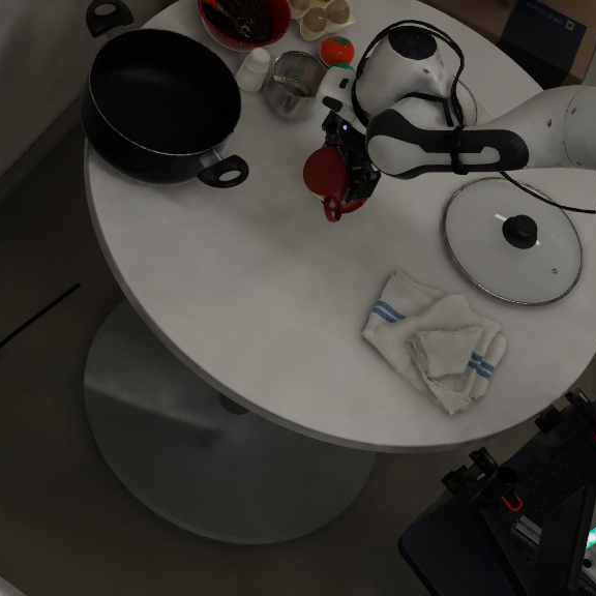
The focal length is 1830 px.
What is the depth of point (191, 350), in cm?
271.4
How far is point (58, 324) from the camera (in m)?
3.553
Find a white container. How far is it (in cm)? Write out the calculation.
Pixel: (254, 67)
Edges: (243, 89), (264, 49)
Span in pixels = sqrt((264 - 243)^2 + (89 - 49)^2) = 45 px
Physical span: about 7.8 cm
Distance from the camera = focal length * physical span / span in pixels = 1830 * 7.8 / 45 = 317.2 cm
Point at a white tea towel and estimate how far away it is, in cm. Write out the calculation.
Pixel: (429, 350)
Edges: (381, 294), (488, 381)
Span in pixels = sqrt((488 - 381)^2 + (381 - 294)^2) = 138 px
Physical span: about 21.4 cm
Distance from the camera = focal length * physical span / span in pixels = 1830 * 21.4 / 138 = 283.8 cm
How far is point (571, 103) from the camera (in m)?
2.382
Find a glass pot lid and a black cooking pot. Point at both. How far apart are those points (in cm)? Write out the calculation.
Glass pot lid: at (513, 254), depth: about 295.8 cm
Black cooking pot: at (171, 135), depth: about 290.7 cm
Offset in the image plane: about 58.3 cm
Depth offset = 295.8 - 290.7 = 5.1 cm
Straight-line distance = sqrt(offset in the image plane^2 + depth offset^2) = sqrt(58.3^2 + 5.1^2) = 58.5 cm
